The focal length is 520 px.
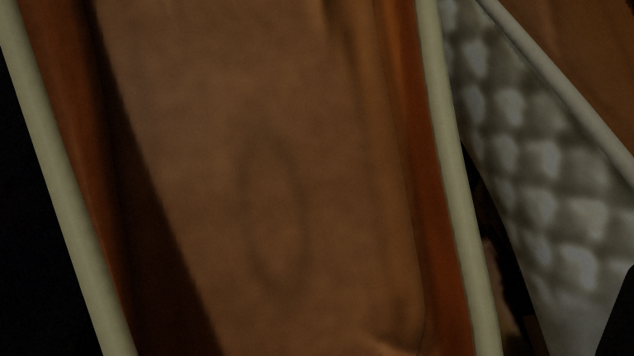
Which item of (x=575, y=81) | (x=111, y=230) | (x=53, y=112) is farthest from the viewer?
(x=575, y=81)

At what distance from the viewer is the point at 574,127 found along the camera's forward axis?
3.85 inches

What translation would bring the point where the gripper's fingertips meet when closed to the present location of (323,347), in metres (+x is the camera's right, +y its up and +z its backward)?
(0.004, -0.022, -0.019)

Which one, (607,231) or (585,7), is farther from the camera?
(585,7)

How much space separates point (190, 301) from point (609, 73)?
129 millimetres

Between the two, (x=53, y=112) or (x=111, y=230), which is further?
(x=111, y=230)

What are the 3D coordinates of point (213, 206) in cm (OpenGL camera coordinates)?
(-2.0, -0.5, -9.8)

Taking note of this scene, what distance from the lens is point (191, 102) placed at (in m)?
0.100

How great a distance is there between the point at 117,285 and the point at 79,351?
24mm

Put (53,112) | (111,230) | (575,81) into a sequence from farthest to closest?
1. (575,81)
2. (111,230)
3. (53,112)

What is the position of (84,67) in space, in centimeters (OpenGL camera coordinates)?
(-4.2, 2.0, -9.3)

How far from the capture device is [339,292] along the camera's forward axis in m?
0.102

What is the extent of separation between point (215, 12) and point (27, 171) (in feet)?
0.197

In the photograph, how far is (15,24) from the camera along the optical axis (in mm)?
62

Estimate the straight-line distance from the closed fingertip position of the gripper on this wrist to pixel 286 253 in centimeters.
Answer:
1.9

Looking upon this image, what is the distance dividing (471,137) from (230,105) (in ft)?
0.200

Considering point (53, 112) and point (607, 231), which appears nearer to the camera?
point (53, 112)

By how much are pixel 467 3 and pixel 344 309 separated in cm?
7.1

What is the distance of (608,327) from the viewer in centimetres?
7.0

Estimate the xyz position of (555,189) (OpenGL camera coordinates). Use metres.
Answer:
(0.048, -0.002, -0.104)

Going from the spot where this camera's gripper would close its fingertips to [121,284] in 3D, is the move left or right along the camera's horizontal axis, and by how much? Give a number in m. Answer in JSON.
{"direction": "left", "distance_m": 0.031}

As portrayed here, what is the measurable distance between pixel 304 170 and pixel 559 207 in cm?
5.2

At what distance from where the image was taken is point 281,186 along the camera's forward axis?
101 millimetres

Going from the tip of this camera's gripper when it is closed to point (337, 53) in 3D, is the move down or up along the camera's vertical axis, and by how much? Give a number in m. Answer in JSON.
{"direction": "up", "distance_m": 0.037}

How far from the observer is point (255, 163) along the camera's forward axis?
0.101 metres

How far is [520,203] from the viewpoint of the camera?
0.376ft

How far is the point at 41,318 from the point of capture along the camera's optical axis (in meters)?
0.110
